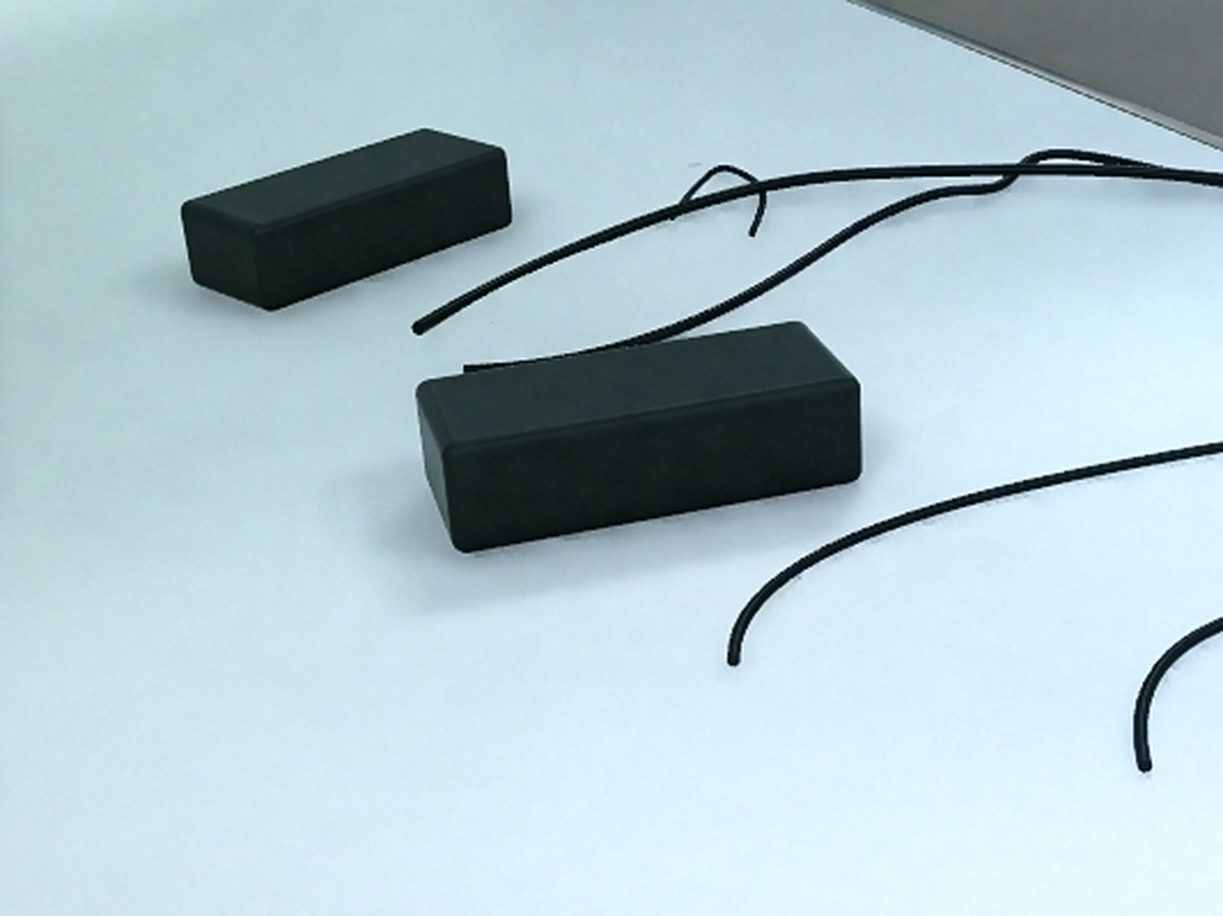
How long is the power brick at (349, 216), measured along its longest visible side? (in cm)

around 11.7 centimeters

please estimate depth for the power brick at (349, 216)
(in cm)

around 65.5 centimeters

